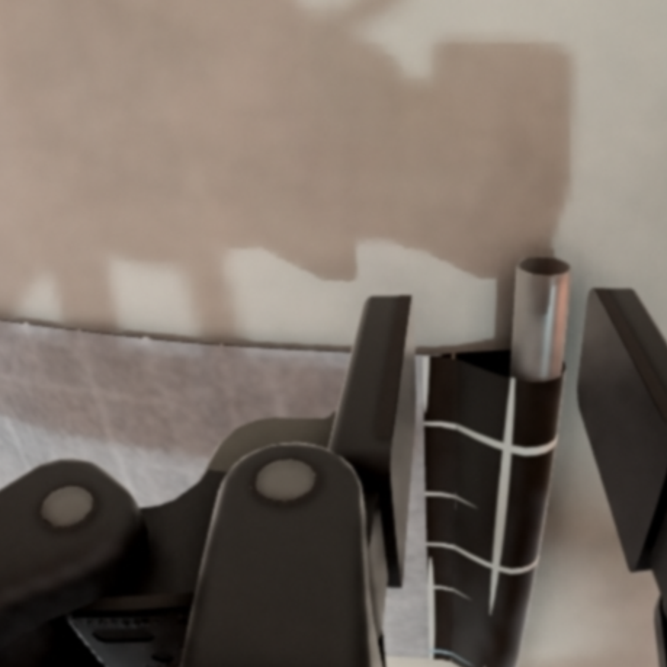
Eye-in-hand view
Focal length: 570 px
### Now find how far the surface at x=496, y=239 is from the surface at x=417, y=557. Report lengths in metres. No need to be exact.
Roughly 0.10 metres in a straight line.

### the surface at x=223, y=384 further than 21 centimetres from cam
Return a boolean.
false

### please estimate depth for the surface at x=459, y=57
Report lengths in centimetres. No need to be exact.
Roughly 9 centimetres.

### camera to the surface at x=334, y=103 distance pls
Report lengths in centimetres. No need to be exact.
Close to 10 centimetres.

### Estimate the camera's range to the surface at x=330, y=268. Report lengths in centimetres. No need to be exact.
12 centimetres, roughly.

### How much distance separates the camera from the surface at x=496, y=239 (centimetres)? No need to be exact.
That's 11 centimetres.

